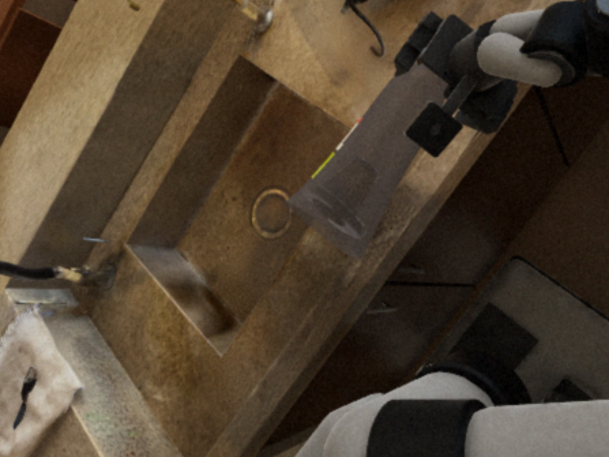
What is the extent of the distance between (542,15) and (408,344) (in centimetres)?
106.9

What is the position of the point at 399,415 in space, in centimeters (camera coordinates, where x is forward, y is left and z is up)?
(35.2, -6.1, -12.0)

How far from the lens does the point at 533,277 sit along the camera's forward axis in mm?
1435

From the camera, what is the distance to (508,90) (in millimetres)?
558

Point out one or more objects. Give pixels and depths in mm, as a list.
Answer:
- sink [166, 203]: 1047 mm
- small curved tap [258, 15]: 888 mm
- white towel [57, 392]: 847 mm

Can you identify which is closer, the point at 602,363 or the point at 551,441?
the point at 551,441

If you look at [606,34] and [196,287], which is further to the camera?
[196,287]

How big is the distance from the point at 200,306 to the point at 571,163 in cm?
108.8

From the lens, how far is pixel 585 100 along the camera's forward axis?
1.16 metres

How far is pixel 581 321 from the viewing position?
4.489 feet

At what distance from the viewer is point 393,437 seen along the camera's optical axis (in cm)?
34.0

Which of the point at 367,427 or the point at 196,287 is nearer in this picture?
the point at 367,427

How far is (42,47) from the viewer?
1.68m

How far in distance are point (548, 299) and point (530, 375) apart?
0.20 meters

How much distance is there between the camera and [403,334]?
1.31 meters

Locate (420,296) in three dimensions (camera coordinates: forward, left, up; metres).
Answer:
(1.189, -0.254, -0.149)

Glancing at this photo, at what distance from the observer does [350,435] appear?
0.36 m

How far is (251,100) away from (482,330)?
2.969 ft
